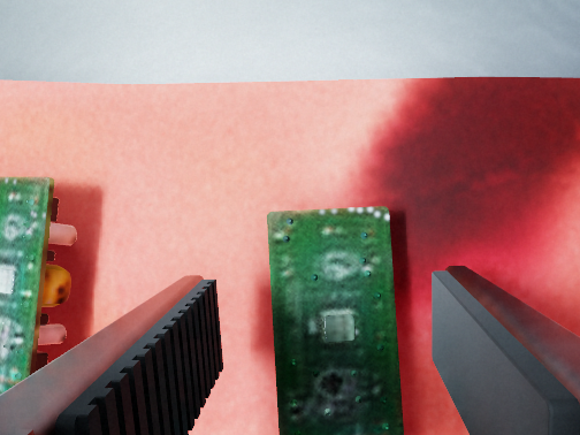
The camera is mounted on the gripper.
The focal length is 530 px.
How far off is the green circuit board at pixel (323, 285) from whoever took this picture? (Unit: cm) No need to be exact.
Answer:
12
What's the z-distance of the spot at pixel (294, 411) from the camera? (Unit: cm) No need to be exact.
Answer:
12
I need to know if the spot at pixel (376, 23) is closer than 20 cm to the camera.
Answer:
yes
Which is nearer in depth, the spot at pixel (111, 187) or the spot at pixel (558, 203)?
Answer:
spot at pixel (558, 203)
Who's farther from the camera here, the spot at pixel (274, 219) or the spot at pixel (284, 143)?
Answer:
spot at pixel (284, 143)
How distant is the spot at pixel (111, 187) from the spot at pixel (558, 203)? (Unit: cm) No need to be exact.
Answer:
12
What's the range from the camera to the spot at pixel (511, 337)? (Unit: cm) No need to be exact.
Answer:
7
